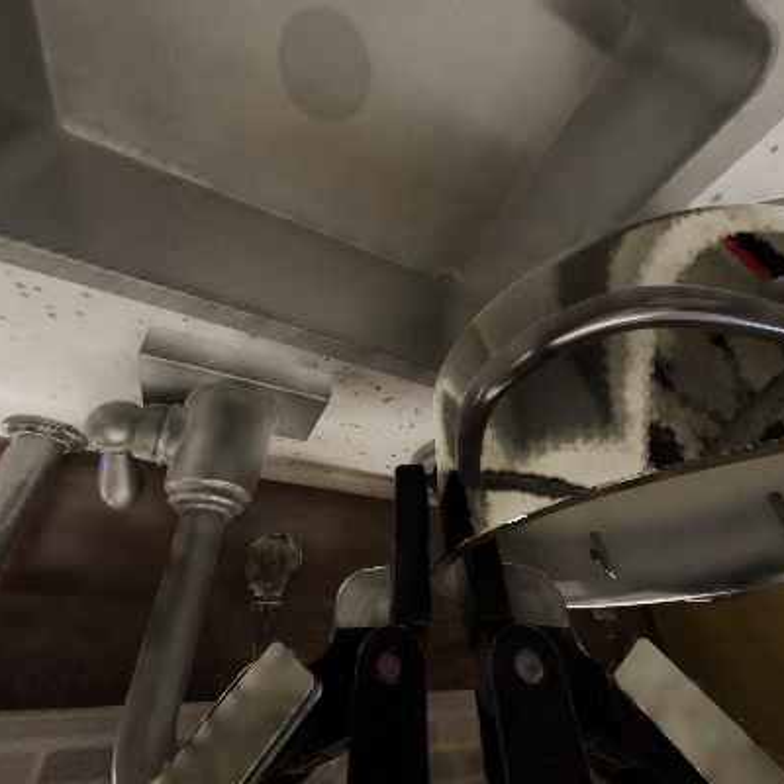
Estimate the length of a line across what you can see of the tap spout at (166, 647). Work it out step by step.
Actual size: about 1.8 cm
Endpoints: (143, 643), (193, 653)
Apparent size = sqrt((193 - 143)^2 + (653 - 643)^2) = 51 px
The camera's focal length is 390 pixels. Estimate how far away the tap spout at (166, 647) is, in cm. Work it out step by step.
Distance = focal length * actual size / apparent size = 390 * 1.8 / 51 = 13.8 cm
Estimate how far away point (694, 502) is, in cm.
14.6
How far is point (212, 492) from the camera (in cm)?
16.5
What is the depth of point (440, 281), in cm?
24.6
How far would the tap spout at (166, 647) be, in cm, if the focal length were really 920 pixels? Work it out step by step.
Distance = focal length * actual size / apparent size = 920 * 1.8 / 51 = 32.5 cm
